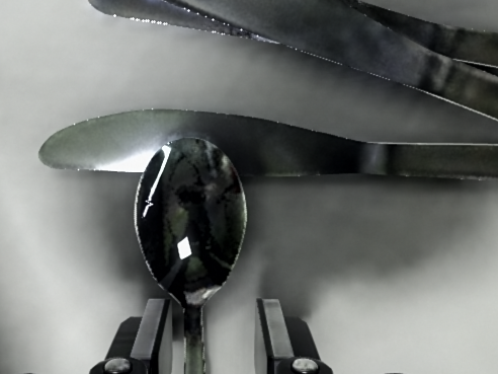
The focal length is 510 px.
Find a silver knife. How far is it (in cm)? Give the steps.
Location: (264, 146)
Opposite edges: (288, 176), (290, 124)
Size in pixels = √((290 - 288)² + (176 - 124)²) = 52 px
Actual size ≈ 1.5 cm
Depth = focal length × actual size / size in pixels = 510 × 1.5 / 52 = 14.7 cm
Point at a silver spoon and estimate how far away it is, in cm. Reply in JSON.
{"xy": [174, 222], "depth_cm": 14.1}
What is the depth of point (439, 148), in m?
0.148
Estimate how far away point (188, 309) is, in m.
0.150
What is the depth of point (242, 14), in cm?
14.1
